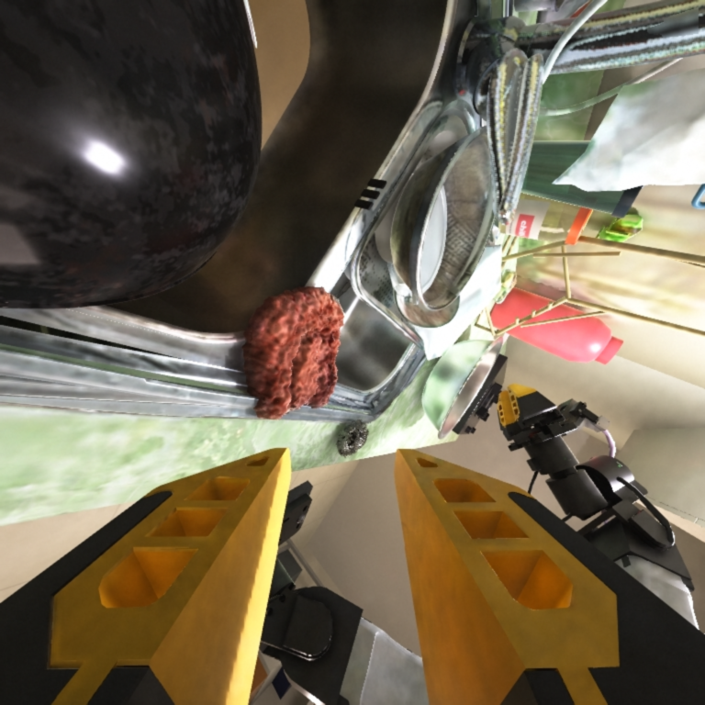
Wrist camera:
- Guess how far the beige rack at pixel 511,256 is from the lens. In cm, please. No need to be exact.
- Approximately 52cm.
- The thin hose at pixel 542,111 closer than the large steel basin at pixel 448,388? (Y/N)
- Y.
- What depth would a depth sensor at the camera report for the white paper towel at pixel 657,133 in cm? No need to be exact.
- Approximately 24cm.
